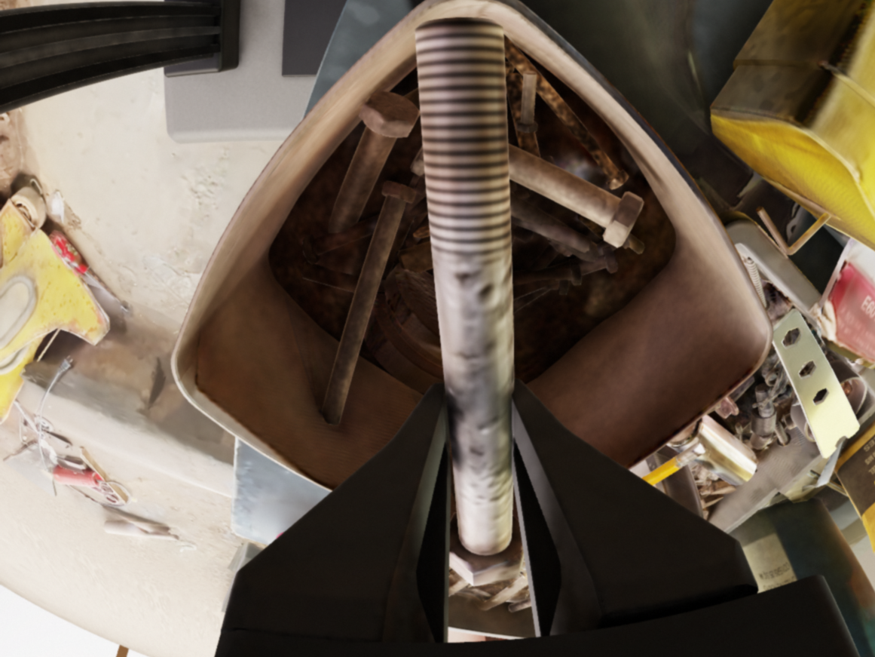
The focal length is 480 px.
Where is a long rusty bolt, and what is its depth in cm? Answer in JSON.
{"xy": [484, 344], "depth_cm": 9.3}
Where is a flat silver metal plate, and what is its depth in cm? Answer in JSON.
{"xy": [839, 413], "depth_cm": 24.2}
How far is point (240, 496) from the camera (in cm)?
31.3
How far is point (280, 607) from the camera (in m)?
0.04
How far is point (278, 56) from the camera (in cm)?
73.3
